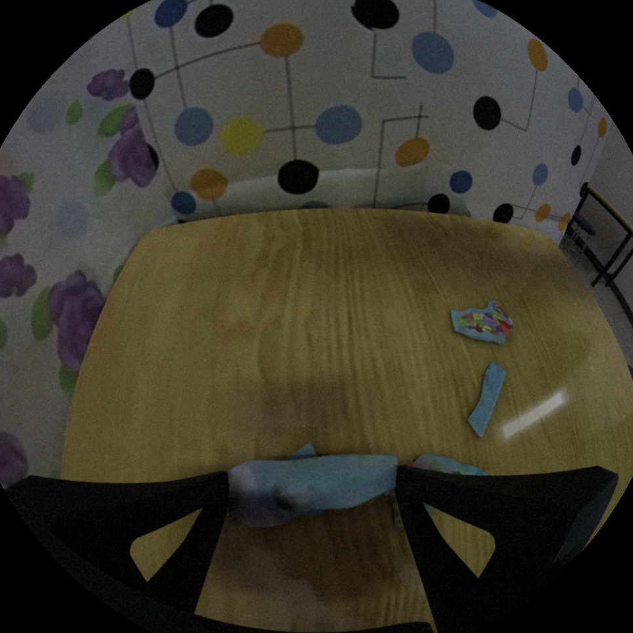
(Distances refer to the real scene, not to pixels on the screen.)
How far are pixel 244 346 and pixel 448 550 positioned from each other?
154 mm

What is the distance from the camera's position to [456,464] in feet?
0.350

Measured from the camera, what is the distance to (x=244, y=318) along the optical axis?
0.170 metres

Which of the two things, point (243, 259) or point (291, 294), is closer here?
point (291, 294)

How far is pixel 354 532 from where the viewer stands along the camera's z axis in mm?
92

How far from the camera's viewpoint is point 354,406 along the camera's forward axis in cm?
13.4

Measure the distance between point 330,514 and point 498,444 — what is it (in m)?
0.113

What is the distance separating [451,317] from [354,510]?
5.74 inches

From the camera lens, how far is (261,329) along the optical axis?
0.165 meters

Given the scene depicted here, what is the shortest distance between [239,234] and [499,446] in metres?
0.283

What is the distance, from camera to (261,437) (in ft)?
0.405

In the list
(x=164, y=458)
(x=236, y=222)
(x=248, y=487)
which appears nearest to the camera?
(x=248, y=487)

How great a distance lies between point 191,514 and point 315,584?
0.255ft

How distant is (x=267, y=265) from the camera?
201 millimetres

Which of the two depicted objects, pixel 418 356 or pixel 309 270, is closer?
pixel 418 356

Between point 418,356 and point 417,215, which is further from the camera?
point 417,215

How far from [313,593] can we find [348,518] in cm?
5.2

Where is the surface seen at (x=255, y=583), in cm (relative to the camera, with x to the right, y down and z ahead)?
(-3.2, 14.1, 7.1)

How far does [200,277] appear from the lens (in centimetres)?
19.5

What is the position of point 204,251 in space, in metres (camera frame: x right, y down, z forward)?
(-0.108, -0.063, 0.216)

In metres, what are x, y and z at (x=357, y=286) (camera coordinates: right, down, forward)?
(0.032, -0.023, 0.187)

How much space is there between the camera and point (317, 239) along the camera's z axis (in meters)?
0.222

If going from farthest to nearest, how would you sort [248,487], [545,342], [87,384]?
[545,342] → [87,384] → [248,487]
